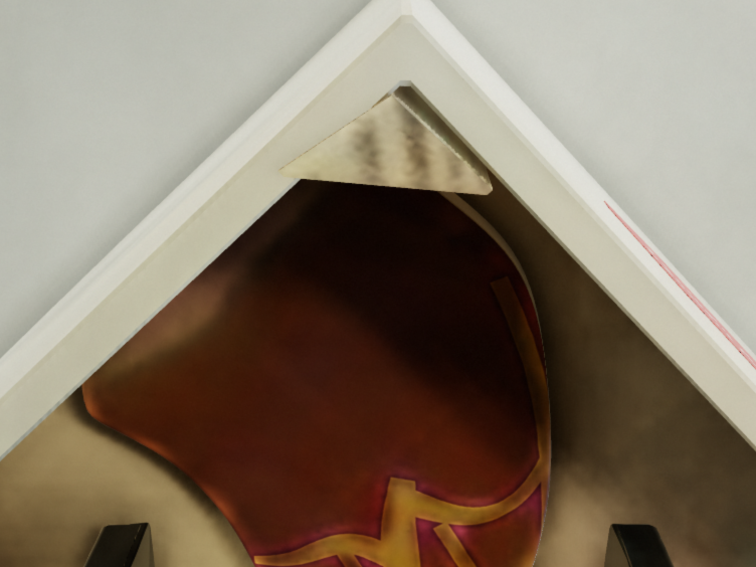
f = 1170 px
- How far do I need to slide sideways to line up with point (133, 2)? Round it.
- 4 centimetres left.
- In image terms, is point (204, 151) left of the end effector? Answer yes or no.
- Yes.
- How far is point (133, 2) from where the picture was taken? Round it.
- 17 centimetres.
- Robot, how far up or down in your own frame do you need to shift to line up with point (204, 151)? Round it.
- 6 centimetres up.
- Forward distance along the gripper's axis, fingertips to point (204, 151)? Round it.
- 1 centimetre.
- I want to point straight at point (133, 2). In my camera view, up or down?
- Up.
